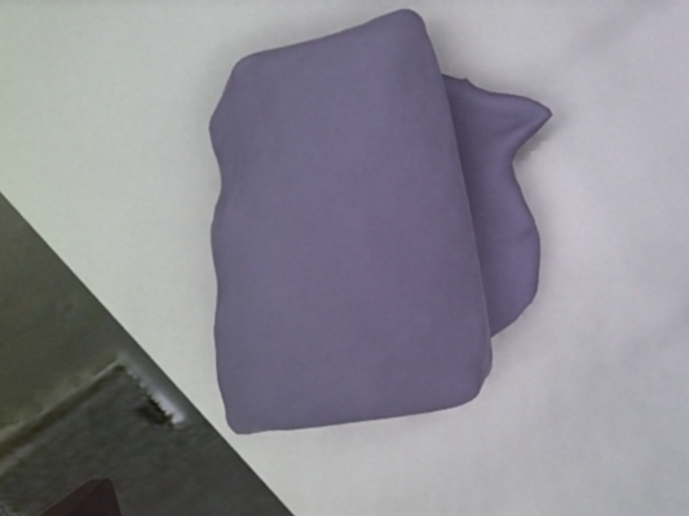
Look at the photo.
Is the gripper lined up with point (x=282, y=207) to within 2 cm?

no

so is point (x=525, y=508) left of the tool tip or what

no

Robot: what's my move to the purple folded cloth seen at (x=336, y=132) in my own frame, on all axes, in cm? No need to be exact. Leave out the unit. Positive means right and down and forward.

[-2, -2, 10]

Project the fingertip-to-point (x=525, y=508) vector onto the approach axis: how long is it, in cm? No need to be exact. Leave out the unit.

12

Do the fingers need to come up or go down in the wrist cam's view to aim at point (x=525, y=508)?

down

